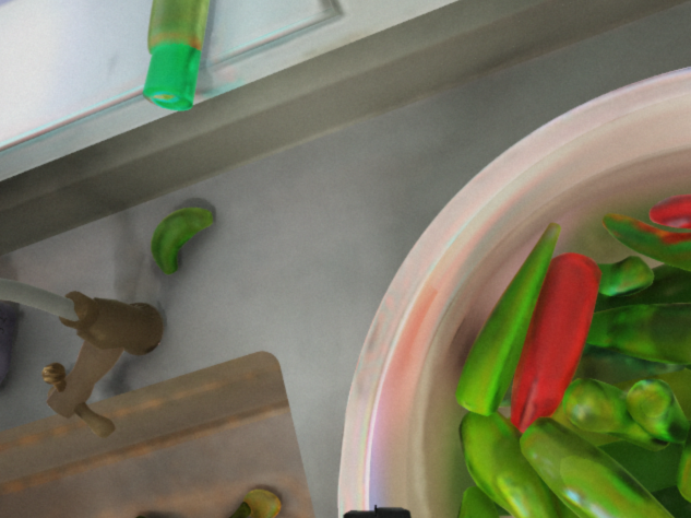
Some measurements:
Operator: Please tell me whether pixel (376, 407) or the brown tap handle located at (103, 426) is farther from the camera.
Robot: The brown tap handle located at (103, 426)
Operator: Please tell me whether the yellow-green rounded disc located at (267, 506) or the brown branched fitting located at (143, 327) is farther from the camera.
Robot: The yellow-green rounded disc
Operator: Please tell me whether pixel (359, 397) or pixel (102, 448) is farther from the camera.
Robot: Pixel (102, 448)
